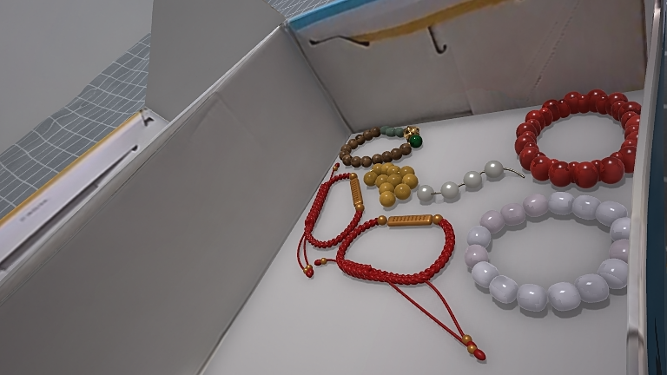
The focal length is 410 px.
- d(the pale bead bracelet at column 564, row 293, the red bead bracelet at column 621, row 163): 8.3 cm.
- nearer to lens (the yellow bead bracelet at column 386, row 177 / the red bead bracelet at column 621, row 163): The red bead bracelet.
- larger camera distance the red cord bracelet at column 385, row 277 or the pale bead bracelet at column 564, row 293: The red cord bracelet.
